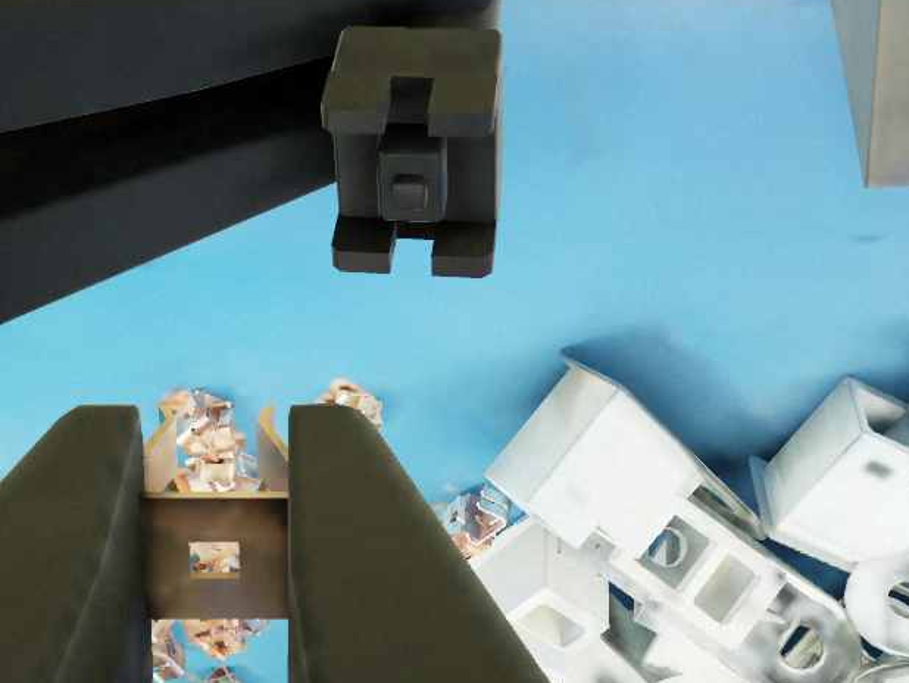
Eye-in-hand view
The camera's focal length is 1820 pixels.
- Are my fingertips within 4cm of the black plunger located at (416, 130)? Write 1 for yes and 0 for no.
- 1
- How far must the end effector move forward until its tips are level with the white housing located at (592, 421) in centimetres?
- ~15.4cm
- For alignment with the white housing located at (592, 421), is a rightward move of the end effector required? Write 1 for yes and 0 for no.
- 1
